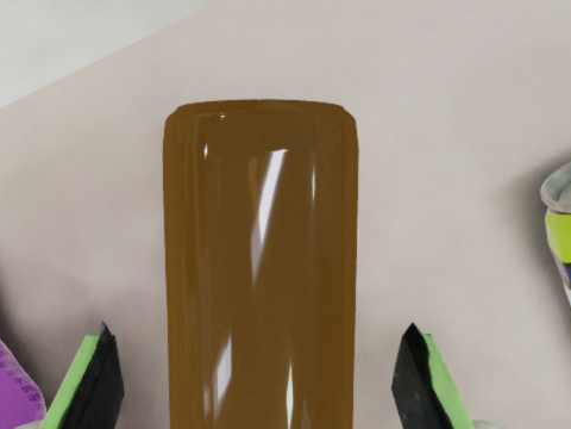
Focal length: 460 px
Which direction, left or right, aligns the end effector with the spot at <491, 297>? Tell me briefly.
Confirmed: right.
How far does the TCP still need to travel forward to reach the level of the spot at <491, 297>? Tell me briefly.
Around 0.024 metres forward.
